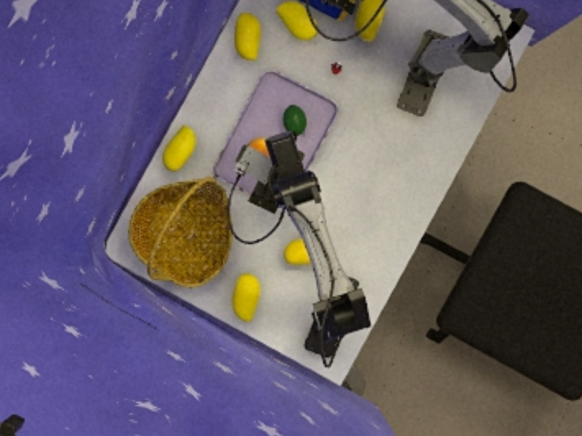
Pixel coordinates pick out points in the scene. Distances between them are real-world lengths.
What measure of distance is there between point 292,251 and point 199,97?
442mm

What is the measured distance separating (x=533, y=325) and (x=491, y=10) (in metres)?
1.070

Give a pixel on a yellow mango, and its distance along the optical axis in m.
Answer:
(243, 312), 1.629 m

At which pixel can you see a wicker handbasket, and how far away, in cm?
(153, 236), 165.9 cm

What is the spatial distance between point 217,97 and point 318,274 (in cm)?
63.8

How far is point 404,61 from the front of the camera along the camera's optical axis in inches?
66.67

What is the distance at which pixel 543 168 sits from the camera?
2457mm

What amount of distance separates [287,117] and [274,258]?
0.342 metres

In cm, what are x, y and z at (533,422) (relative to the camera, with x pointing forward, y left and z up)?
(245.6, -82.6, -69.9)

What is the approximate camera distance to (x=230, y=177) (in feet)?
5.494

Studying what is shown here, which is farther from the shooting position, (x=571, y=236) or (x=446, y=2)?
(x=571, y=236)

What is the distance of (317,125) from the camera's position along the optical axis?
168.3 cm

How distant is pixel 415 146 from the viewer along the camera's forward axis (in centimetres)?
169.5

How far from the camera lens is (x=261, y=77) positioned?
5.470 ft

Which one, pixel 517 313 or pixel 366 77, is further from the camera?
pixel 517 313

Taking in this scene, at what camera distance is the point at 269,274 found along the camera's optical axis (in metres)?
1.681

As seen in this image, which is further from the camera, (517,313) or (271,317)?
(517,313)

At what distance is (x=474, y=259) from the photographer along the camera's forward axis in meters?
1.986

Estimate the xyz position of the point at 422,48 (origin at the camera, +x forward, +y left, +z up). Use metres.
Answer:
(1.538, -0.285, 0.373)
